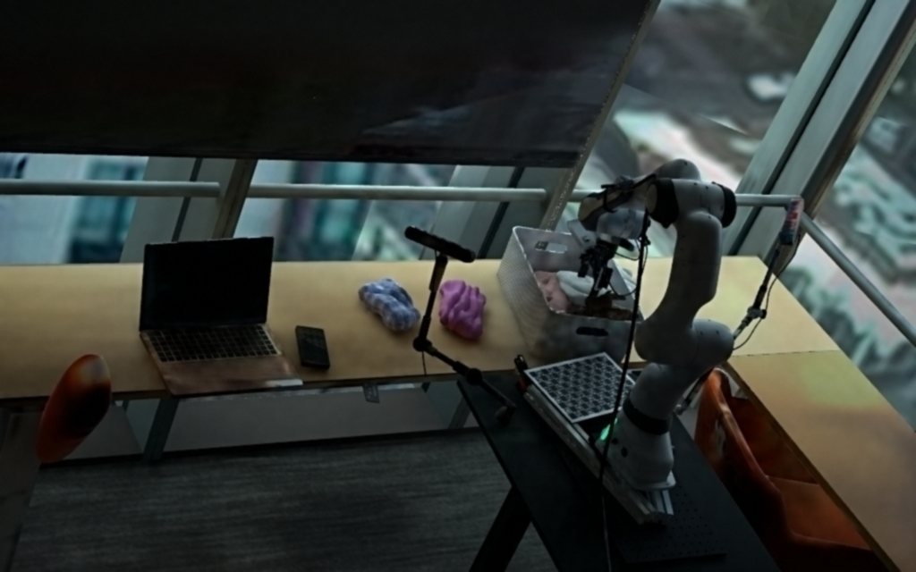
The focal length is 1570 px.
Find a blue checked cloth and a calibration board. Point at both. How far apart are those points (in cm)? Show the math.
Blue checked cloth: at (394, 305), depth ≈ 403.3 cm
Calibration board: at (573, 392), depth ≈ 395.5 cm
Offset in the image plane ≈ 50.4 cm
Depth offset = 403.3 - 395.5 = 7.8 cm
Distance = √(offset in the image plane² + depth offset²) = √(50.4² + 7.8²) = 51.0 cm
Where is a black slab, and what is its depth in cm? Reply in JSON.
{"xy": [309, 353], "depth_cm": 380.5}
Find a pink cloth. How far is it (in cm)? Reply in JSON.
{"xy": [467, 308], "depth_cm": 417.0}
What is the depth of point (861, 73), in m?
4.850
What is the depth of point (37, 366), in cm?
345.7
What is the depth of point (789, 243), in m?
3.970
